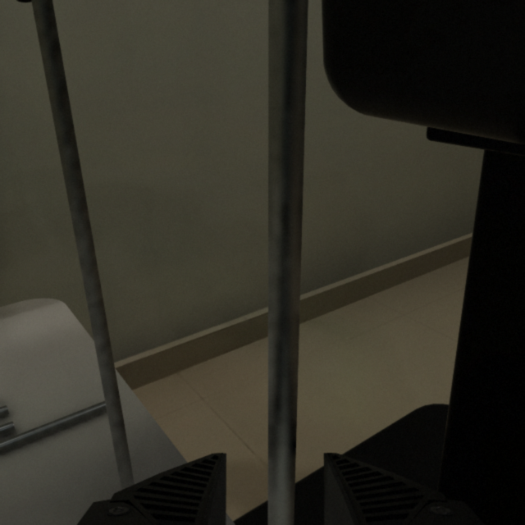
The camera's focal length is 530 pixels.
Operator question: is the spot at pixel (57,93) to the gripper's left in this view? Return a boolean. true
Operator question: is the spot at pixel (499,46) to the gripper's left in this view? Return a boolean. false
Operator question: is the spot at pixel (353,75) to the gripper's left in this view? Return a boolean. false
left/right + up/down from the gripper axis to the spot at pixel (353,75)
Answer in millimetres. 48 millimetres right, 194 millimetres up
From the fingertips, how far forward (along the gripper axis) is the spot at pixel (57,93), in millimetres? approx. 66 millimetres
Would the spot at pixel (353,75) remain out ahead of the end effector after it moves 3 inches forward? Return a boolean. true
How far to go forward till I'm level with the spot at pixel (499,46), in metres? approx. 0.039 metres
